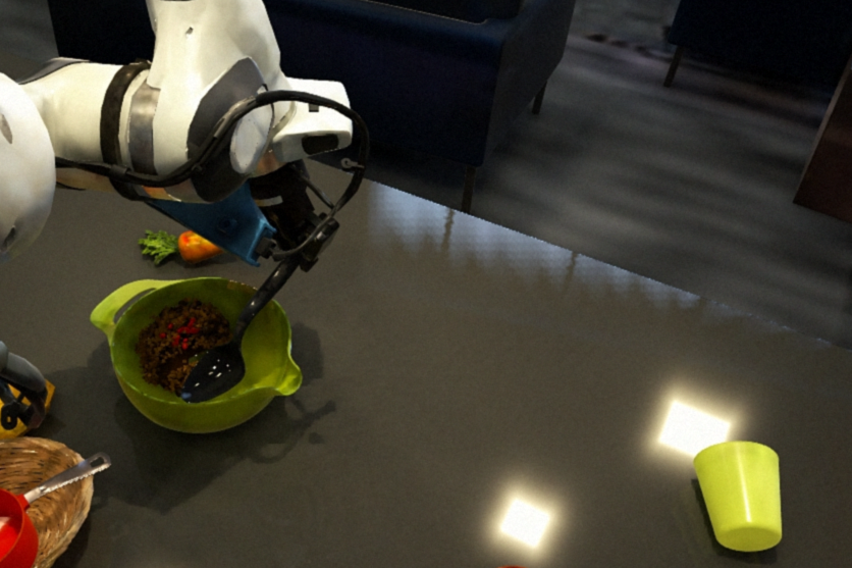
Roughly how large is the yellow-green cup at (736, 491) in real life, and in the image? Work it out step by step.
Actual size ~ 10.2 cm
Endpoints: (735, 441), (739, 550)
Size in pixels = sqrt((739 - 735)**2 + (550 - 441)**2) = 109 px
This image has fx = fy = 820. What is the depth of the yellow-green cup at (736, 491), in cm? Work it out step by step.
Depth = focal length * actual size / size in pixels = 820 * 10.2 / 109 = 76.7 cm
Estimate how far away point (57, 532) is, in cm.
77.4
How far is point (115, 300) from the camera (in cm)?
90.2
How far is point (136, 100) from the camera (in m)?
0.574
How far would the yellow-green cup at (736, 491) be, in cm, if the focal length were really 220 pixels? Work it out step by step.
Depth = focal length * actual size / size in pixels = 220 * 10.2 / 109 = 20.6 cm
